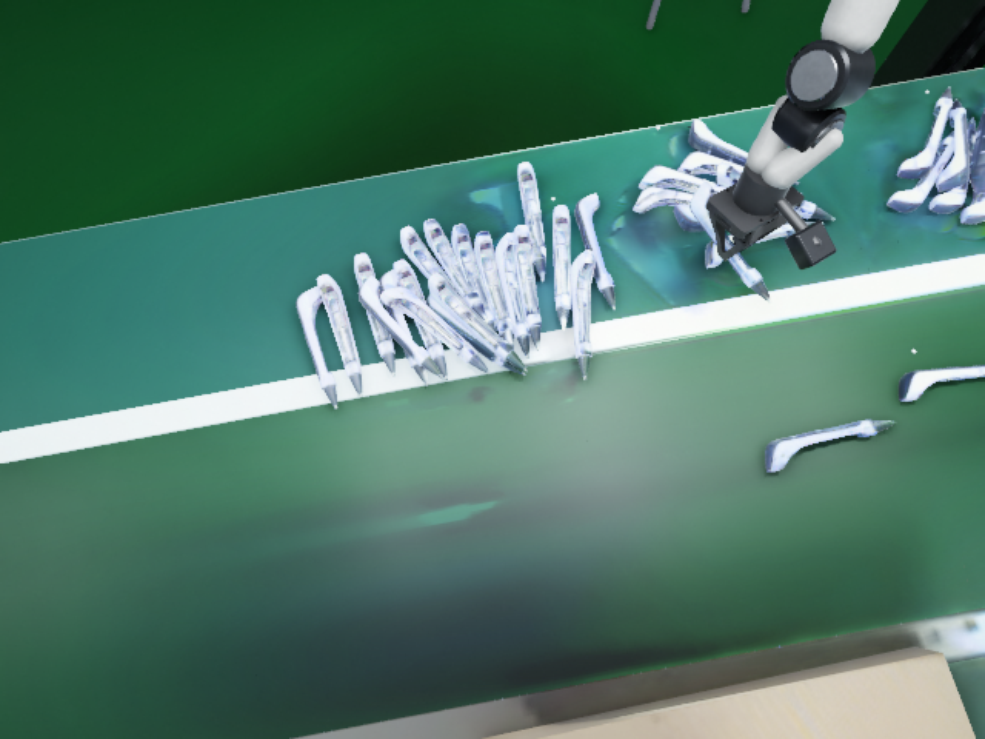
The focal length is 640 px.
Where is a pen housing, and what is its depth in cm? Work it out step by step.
Location: (914, 379)
Opposite edges: (899, 390), (971, 366)
Size in the image = √((971 − 899)² + (390 − 366)²) = 76 px
Real size ≈ 9.9 cm
Depth = focal length × real size / size in the image = 640 × 9.9 / 76 = 83.4 cm
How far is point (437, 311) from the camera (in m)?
0.88
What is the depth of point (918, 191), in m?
0.91
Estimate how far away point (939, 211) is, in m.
0.92
